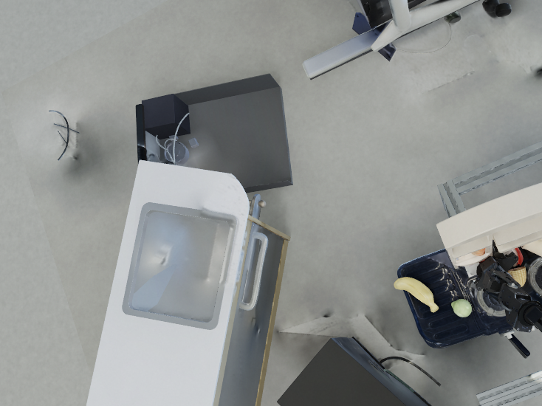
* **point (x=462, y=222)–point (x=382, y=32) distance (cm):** 109
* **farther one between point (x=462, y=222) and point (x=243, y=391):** point (x=243, y=391)
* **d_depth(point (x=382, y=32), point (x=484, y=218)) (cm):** 96
